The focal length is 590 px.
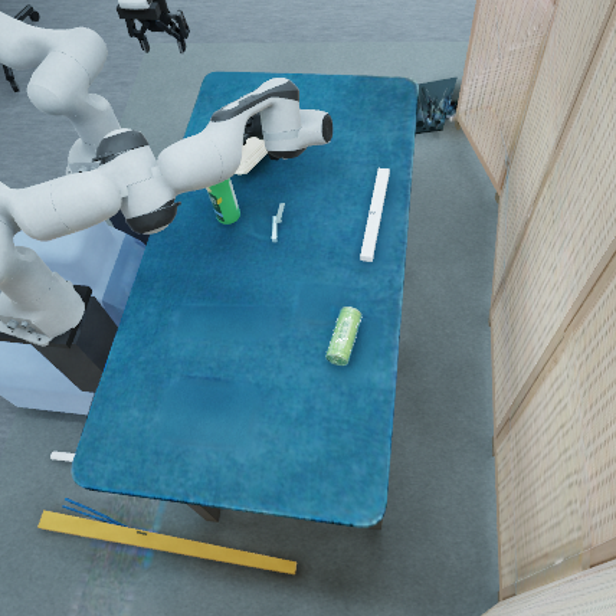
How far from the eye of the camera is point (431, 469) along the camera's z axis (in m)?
1.948

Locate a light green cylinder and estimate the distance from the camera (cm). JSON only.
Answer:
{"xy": [336, 347], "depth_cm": 136.2}

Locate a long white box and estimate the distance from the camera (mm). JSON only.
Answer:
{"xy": [377, 215], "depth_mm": 1589}

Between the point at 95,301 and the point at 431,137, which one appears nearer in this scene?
the point at 95,301

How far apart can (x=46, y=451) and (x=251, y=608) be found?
90.1 centimetres

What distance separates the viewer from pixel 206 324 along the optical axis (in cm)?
149.0

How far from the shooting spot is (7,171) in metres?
2.821

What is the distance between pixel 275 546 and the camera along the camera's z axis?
187.2 centimetres

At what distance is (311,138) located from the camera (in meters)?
1.459

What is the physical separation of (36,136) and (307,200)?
190.2 cm

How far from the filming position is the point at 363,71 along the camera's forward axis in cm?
296.9

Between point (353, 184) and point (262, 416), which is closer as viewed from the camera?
point (262, 416)

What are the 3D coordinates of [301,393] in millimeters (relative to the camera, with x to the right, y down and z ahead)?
(-15, 198, 1373)

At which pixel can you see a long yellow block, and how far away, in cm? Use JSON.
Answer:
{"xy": [72, 524], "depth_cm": 193.4}

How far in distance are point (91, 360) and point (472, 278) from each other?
1435 millimetres

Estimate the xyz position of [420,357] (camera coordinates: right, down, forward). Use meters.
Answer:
(0.412, 0.181, 2.155)

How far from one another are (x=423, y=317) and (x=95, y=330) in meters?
1.192

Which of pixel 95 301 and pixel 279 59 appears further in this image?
pixel 279 59

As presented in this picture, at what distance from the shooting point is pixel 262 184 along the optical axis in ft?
5.605

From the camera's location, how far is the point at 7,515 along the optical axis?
1999mm
